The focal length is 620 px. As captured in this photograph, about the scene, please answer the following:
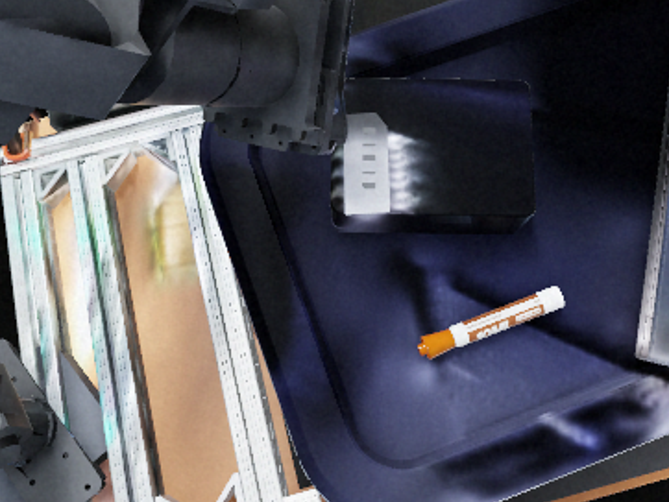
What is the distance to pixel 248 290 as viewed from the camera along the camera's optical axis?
49.0 cm

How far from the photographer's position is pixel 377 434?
47.9 cm

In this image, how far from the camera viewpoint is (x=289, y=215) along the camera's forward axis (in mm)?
526

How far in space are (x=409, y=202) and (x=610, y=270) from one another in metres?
0.182

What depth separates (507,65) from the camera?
21.86 inches

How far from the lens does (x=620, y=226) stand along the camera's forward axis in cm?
51.6

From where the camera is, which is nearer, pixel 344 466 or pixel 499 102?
pixel 344 466

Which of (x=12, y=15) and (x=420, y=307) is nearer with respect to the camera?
(x=12, y=15)

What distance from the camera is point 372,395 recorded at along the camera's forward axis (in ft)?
1.597

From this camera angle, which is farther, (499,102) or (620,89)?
(620,89)

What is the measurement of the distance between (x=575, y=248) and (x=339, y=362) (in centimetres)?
21.7

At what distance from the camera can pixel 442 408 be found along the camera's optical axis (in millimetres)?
483

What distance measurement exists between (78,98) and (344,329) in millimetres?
311

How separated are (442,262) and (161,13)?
32.3 cm

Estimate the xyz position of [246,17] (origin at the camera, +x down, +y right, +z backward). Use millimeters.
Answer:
(-112, -42, -301)

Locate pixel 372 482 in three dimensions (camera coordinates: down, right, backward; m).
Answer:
(0.170, 0.028, -0.450)

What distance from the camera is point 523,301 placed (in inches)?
19.17

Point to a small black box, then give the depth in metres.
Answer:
(405, 144), 0.481 metres
